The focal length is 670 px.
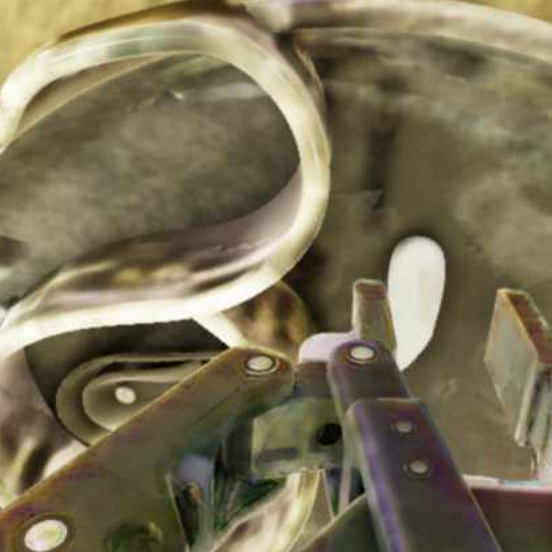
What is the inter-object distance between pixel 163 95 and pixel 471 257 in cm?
9.2

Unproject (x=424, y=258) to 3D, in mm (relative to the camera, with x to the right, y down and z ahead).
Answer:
(40, -5, 181)

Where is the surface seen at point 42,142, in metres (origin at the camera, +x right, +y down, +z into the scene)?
(-0.056, -0.032, 0.169)

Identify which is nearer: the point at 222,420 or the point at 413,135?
the point at 222,420

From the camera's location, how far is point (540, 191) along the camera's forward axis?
0.170m

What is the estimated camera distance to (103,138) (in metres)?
0.173

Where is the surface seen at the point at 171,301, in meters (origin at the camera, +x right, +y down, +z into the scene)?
(-0.024, 0.006, 0.158)

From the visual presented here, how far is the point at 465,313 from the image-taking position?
0.649 feet

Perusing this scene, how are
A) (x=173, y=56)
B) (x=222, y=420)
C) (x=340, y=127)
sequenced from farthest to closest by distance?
(x=340, y=127)
(x=173, y=56)
(x=222, y=420)

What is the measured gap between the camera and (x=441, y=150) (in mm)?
169

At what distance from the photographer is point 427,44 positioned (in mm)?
142

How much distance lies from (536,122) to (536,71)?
0.018 metres

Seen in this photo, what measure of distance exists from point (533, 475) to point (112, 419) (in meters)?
0.138

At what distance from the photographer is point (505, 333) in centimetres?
15.0

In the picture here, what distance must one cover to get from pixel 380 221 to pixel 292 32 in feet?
0.200

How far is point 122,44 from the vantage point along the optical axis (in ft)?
0.428

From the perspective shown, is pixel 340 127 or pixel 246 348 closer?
pixel 246 348

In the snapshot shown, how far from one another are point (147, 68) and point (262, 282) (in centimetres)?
5.3

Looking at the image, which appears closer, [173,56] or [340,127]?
[173,56]

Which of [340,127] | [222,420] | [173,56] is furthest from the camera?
[340,127]

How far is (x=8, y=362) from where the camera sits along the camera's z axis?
20.9 centimetres

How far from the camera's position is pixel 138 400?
0.221 m

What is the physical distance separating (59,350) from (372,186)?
4.44 inches
